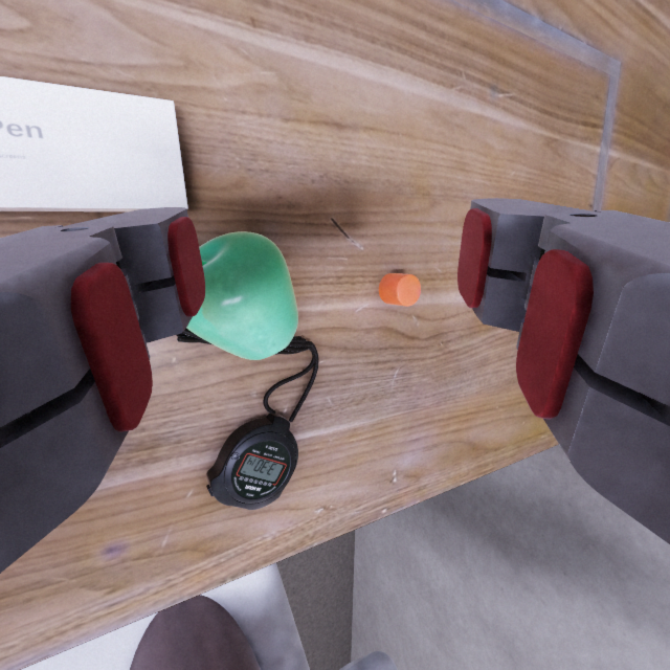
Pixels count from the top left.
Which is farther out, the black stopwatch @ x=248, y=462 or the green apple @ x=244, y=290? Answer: The black stopwatch
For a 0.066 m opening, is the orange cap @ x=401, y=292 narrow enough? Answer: Yes
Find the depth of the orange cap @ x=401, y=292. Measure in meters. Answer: 0.296 m
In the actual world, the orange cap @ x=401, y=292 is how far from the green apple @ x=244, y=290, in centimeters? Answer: 15.0 cm
